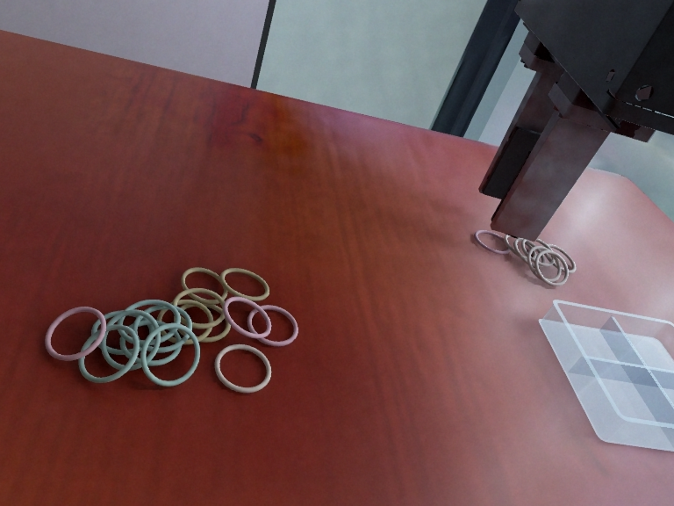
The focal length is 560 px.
Operator: Please verify whether the lens is less than 0.5 m from the spot at pixel x=275, y=210. Write 1 for yes and 0 for no.
Robot: 1
Operator: From the camera, how far is the spot at pixel x=391, y=149? A rough figure will do.
Robot: 0.38 m
Operator: Please report how much more distance separates the camera from the spot at pixel x=541, y=336 than from the light blue hair tie at x=196, y=341. A rough figure will do.
Robot: 0.08 m
Operator: farther from camera: the spot at pixel x=98, y=490 than the pale yellow ring at x=237, y=270? Write 1 for yes and 0 for no.
Robot: 0
Operator: Distance between the clear plastic case at x=646, y=372 and the light blue hair tie at x=196, y=341 please
A rough figure will do.
Robot: 0.19 m
Operator: What distance separates the spot at pixel x=65, y=408 from the camera? A rough figure will do.
Robot: 0.16 m
Operator: Hey, which is nearer the camera, the pink hair tie at x=224, y=307 or the clear plastic case at x=646, y=372?
Robot: the pink hair tie
Operator: What is the Euclidean distance between the spot at pixel x=275, y=210 and the pink hair tie at x=224, y=307? A rough figure will do.
Robot: 0.09 m
